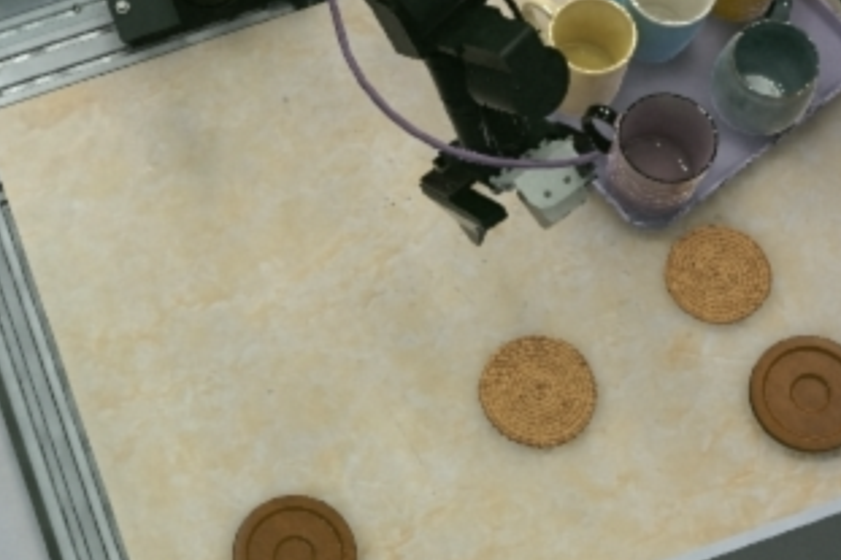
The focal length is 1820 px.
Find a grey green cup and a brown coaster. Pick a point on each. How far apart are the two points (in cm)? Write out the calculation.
Grey green cup: at (742, 85), depth ≈ 167.1 cm
Brown coaster: at (828, 409), depth ≈ 165.8 cm
Offset across the image ≈ 30.7 cm
Depth offset = 167.1 - 165.8 = 1.3 cm
Distance = sqrt(offset across the image^2 + depth offset^2) = sqrt(30.7^2 + 1.3^2) = 30.7 cm
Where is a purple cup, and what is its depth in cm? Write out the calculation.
Position in the image: (655, 125)
Opposite edges: (643, 97), (665, 213)
Size in the image = sqrt((665 - 643)^2 + (213 - 97)^2) = 118 px
Actual size ≈ 10.9 cm
Depth = focal length * actual size / size in the image = 1820 * 10.9 / 118 = 168.1 cm
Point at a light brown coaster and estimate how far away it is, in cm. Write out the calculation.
Position in the image: (723, 280)
Opposite edges: (681, 239), (754, 312)
Size in the image = sqrt((754 - 681)^2 + (312 - 239)^2) = 103 px
Actual size ≈ 9.5 cm
Depth = focal length * actual size / size in the image = 1820 * 9.5 / 103 = 167.9 cm
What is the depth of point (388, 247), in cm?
172.0
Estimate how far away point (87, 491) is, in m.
1.664
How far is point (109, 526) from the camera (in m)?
1.655
